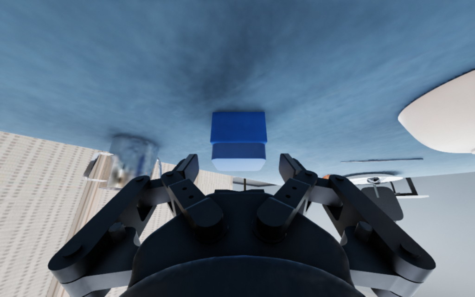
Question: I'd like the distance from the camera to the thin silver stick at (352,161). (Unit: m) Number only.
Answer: 0.359

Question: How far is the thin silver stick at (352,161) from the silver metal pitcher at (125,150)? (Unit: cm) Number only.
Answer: 48.7

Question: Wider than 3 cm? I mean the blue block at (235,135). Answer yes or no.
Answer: yes

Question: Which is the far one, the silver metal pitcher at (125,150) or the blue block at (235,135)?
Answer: silver metal pitcher

